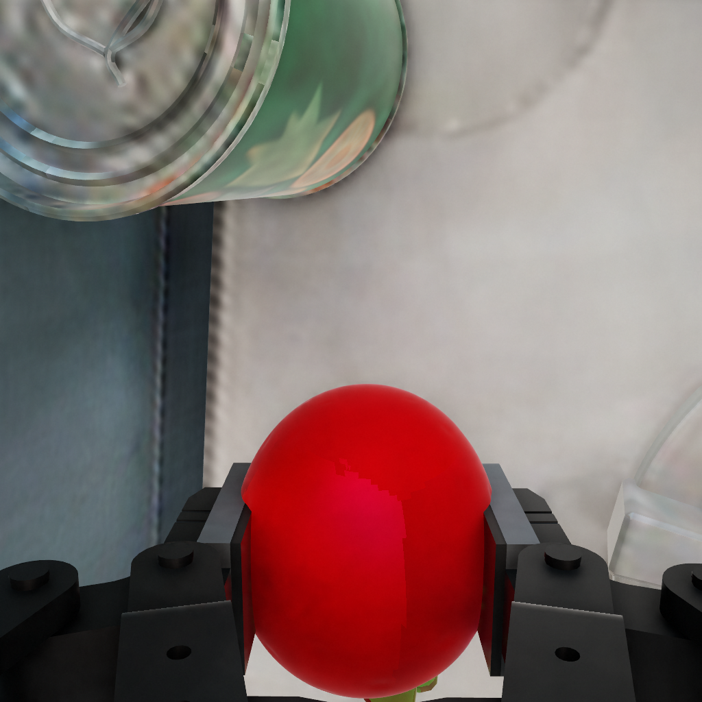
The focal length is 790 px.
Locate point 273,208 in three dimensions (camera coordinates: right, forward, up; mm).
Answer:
(-18, 189, 34)

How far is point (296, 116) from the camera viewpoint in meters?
0.125

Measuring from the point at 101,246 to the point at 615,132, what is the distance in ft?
0.412

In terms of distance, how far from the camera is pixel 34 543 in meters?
0.194

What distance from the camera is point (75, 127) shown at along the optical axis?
0.118 metres

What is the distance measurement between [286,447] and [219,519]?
0.050 ft

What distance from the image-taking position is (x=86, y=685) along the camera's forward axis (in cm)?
10.4

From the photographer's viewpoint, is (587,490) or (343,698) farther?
(343,698)

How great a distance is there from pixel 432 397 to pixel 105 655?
0.102 m

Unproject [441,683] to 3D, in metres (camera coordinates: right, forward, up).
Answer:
(0.023, 0.201, -0.084)

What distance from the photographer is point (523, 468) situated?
0.603ft

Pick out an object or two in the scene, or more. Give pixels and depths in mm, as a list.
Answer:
- red toy strawberry (368,464): 120 mm

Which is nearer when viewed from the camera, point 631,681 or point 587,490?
point 631,681

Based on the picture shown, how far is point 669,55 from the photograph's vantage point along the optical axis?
0.158 meters

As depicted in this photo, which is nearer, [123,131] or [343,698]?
[123,131]

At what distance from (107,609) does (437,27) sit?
0.132 m

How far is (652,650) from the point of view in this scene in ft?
0.335

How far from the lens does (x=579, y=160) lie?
0.167m
